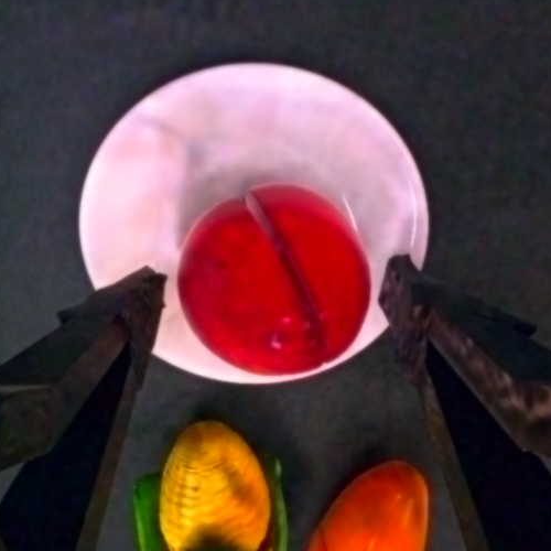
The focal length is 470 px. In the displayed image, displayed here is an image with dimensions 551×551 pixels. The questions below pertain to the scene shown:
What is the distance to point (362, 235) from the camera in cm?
14.1

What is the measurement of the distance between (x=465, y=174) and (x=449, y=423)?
7.2 centimetres

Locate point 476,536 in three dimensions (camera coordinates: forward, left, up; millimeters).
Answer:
(95, -37, -47)

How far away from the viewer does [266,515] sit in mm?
168

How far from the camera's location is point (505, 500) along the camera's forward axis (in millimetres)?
95

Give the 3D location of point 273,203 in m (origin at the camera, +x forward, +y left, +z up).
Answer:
(0.109, 0.001, 0.017)

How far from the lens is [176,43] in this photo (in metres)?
0.12

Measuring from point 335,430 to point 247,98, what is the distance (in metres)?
0.13

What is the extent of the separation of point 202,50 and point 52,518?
11.0 centimetres

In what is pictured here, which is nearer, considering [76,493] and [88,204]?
[76,493]

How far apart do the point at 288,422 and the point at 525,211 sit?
4.33 inches

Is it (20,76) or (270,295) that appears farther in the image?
(20,76)

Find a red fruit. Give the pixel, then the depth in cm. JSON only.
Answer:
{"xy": [266, 333], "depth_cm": 9.9}

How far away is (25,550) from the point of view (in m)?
0.09

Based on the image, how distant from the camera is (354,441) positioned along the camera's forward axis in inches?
7.45

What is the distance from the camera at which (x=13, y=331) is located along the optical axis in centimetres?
15.9

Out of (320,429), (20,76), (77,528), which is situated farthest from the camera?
(320,429)

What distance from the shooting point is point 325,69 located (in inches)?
4.78
